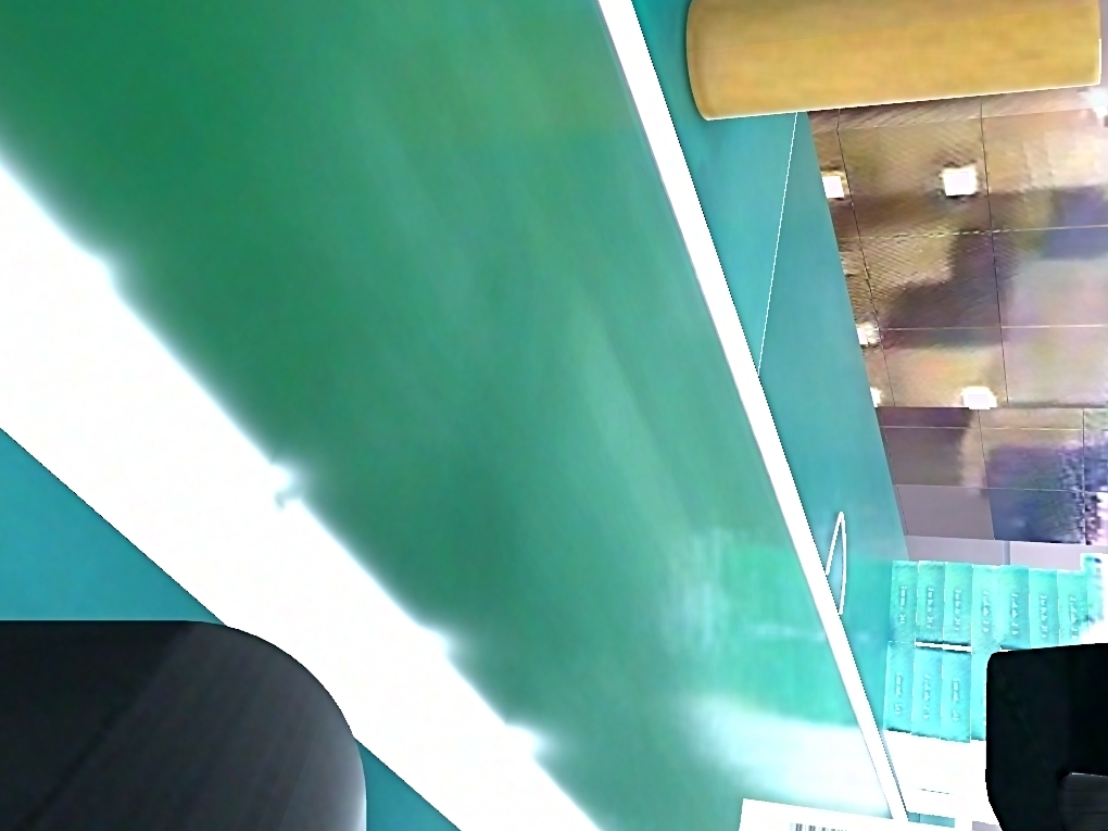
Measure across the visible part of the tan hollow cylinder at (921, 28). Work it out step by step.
Physical size ≈ 25.9 cm
Endpoints: (686, 50), (1100, 12)
Size in pixels = √((1100 − 686)² + (50 − 12)²) = 416 px
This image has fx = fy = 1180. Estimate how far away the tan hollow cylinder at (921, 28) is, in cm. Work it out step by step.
Distance = focal length × physical size / size in pixels = 1180 × 25.9 / 416 = 73.5 cm
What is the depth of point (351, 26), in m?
0.43
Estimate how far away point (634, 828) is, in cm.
68.0
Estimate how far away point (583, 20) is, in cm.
65.4
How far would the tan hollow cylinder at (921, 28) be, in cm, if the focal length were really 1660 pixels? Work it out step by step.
Distance = focal length × physical size / size in pixels = 1660 × 25.9 / 416 = 103.4 cm
